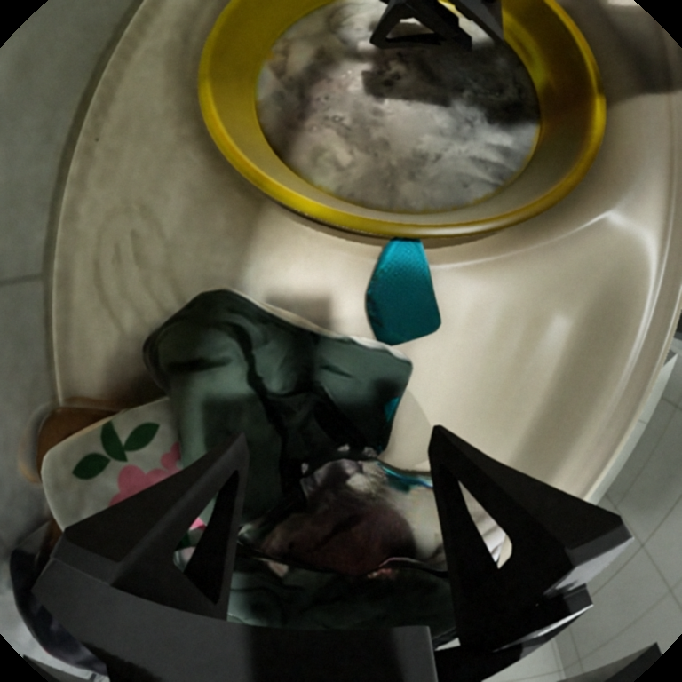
[request] Estimate depth: the dark green garment seen at (304,409). Reply in plain English.
[reply] 20.3cm, roughly.
[request] When you look at this picture and think about how far things are from the camera, which would you say is nearer, point (396,75) or point (236,425)? Reply in plain English.
[reply] Point (236,425).
[request] How far does the camera sit from point (434,95)? Reply in plain English.
[reply] 21.0cm or so.
[request] What's the depth of point (93,466) in this frame? Reply in plain English.
[reply] Maybe 15.3cm.
[request] Depth estimate for point (321,571), please. Reply in plain English.
[reply] Roughly 15.1cm.
[request] Checking: how far is point (297,342) from my camera right now? Reply in plain English.
[reply] The depth is 20.7cm.
[request] How far is it from the dark green garment seen at (304,409) over to point (321,571)? Reply in plain English.
[reply] roughly 10.7cm
[request] Depth reading at point (24,381)? Reply in plain English.
[reply] Point (24,381) sits about 17.5cm away.
